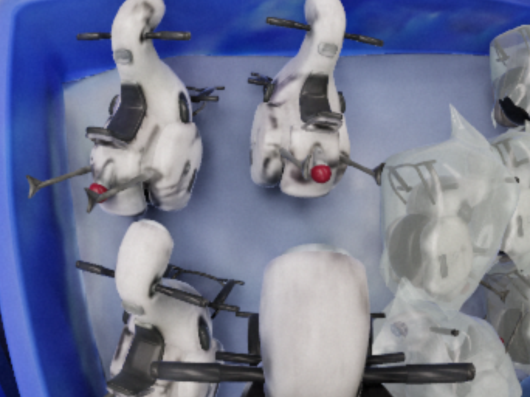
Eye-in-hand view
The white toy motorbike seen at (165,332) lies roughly 12cm from the fingertips.
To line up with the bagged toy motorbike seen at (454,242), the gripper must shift right.
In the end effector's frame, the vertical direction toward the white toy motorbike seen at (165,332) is down.
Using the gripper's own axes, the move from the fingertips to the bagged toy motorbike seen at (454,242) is 10cm right, 4cm down and 14cm forward.
